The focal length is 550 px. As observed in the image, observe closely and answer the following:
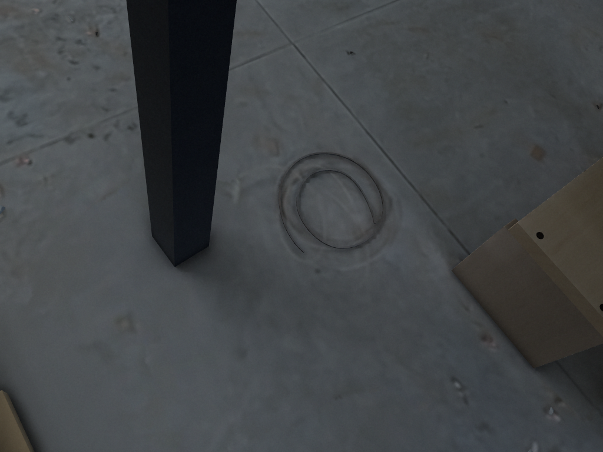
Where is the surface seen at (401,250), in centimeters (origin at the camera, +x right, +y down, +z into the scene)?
(11.4, 2.8, 61.8)

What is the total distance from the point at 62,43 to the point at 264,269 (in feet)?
1.21

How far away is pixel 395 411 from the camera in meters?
0.54

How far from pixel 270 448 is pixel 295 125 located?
367 millimetres

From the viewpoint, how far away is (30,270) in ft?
1.73

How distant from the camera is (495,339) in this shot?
0.59 meters

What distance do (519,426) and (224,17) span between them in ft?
1.60

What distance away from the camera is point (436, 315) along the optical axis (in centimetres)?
59.1

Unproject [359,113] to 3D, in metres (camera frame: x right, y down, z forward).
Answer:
(0.074, -0.143, 0.693)

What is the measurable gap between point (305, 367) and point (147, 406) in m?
0.15

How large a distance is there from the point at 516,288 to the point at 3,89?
1.940 ft

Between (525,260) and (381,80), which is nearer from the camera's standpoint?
(525,260)

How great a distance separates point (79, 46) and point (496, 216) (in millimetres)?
544

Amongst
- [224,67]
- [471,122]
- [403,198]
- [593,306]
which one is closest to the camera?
[224,67]

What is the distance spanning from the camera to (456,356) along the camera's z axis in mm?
574

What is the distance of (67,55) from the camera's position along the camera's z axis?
2.115ft

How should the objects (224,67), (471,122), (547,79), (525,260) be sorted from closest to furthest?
(224,67) → (525,260) → (471,122) → (547,79)

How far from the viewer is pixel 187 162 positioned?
0.40 meters

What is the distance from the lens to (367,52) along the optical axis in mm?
743

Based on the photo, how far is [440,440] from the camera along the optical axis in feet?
1.75

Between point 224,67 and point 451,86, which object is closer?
point 224,67

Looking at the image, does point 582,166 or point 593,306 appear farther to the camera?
point 582,166

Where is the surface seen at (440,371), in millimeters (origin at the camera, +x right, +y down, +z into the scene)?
(144, 151, 564)
